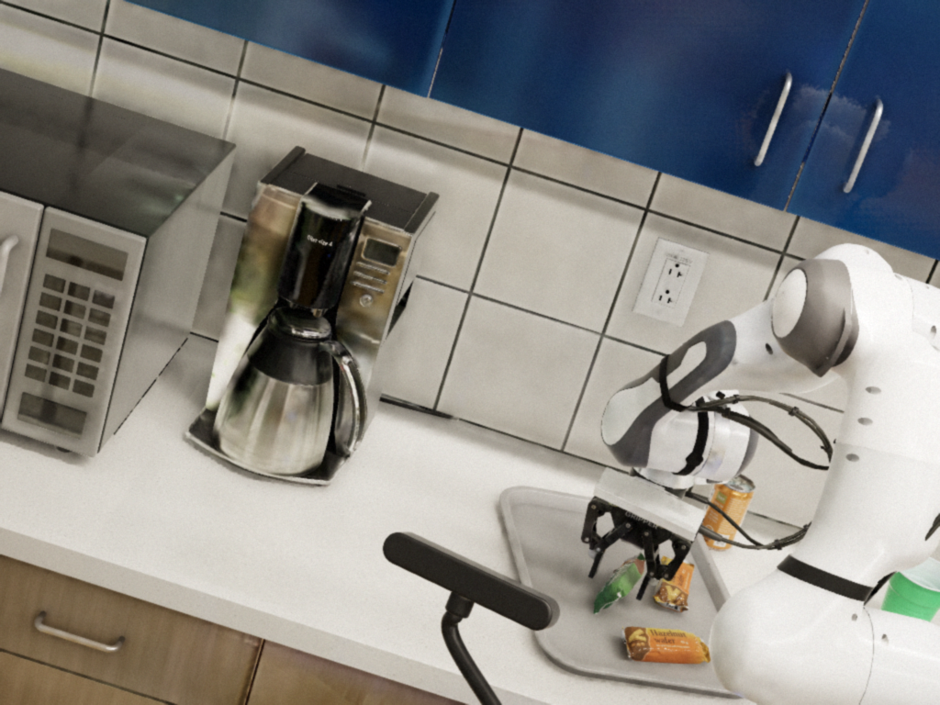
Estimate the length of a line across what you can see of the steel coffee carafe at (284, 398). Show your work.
True size: about 19.3 cm
Opposite edges: (227, 384), (367, 420)
Size in pixels = sqrt((367 - 227)^2 + (420 - 384)^2) = 145 px
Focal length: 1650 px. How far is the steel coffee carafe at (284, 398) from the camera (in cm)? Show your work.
Distance = focal length * true size / size in pixels = 1650 * 19.3 / 145 = 219.6 cm
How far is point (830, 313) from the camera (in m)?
1.53
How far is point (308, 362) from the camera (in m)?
2.12
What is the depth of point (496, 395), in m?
2.46
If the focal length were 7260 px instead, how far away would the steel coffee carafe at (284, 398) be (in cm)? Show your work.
Distance = focal length * true size / size in pixels = 7260 * 19.3 / 145 = 966.3 cm
